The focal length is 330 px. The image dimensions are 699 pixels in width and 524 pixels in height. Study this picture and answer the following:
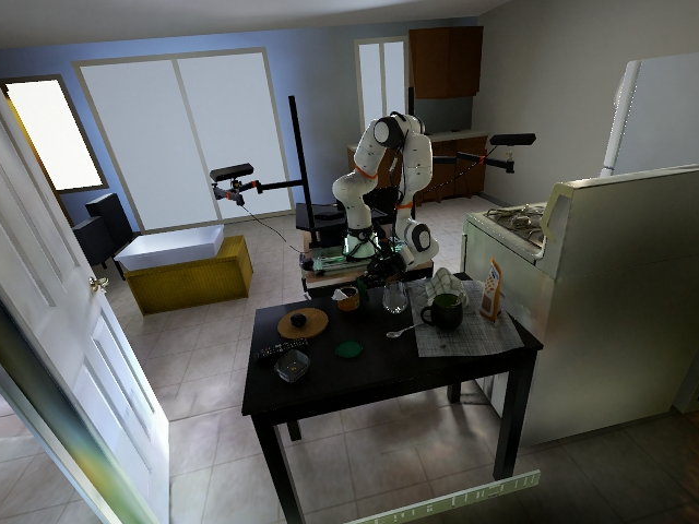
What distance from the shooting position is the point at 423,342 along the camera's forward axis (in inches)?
41.23

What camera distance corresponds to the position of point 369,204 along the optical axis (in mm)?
1960

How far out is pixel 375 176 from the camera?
1406 mm

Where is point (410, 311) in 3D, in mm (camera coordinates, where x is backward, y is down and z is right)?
(-1204, 183, 225)

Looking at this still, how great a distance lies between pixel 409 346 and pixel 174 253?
88.85 inches

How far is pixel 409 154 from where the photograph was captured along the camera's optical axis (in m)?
1.150

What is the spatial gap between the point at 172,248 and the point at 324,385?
2.183 m

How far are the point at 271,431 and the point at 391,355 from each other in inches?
16.26

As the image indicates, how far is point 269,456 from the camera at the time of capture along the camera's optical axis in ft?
3.253

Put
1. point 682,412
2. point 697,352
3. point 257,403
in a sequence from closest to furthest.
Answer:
point 257,403
point 697,352
point 682,412

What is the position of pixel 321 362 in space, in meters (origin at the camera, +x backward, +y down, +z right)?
(-1.014, 0.312, -0.085)

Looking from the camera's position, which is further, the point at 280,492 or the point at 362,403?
the point at 280,492

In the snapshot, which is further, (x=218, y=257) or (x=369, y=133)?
(x=218, y=257)

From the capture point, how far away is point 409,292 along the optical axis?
1.319 metres

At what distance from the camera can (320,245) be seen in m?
1.768

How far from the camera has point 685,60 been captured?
4.155 feet

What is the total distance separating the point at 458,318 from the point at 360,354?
32.8 centimetres

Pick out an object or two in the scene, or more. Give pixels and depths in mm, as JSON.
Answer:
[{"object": "round cork board", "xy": [310, 329], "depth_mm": 1156}, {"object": "clear plastic container", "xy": [293, 360], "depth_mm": 1031}, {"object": "clear stemless glass", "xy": [397, 304], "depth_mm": 1155}, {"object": "mug", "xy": [447, 313], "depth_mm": 1019}, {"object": "orange food pouch", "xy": [492, 309], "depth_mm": 1081}, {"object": "grey woven placemat", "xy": [478, 340], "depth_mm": 1027}]
